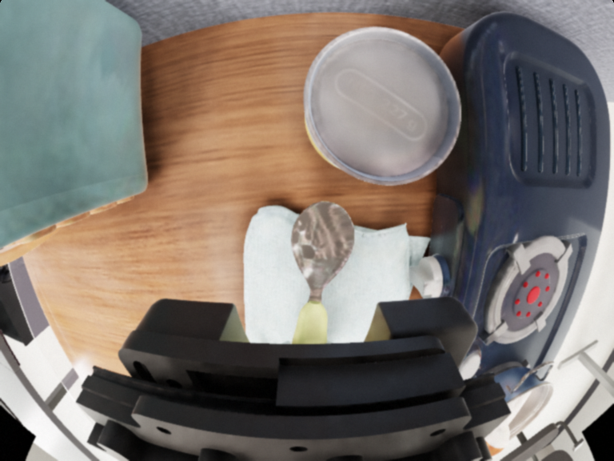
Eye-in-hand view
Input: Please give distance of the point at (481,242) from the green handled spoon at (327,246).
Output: roughly 0.082 m
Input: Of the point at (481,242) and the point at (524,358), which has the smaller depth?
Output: the point at (481,242)
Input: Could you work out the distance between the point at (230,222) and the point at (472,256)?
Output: roughly 0.141 m
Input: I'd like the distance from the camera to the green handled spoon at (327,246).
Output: roughly 0.131 m
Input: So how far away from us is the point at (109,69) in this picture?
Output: roughly 0.082 m
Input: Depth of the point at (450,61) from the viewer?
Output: roughly 0.110 m
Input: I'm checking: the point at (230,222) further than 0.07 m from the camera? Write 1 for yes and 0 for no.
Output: 1
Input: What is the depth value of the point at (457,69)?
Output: roughly 0.103 m
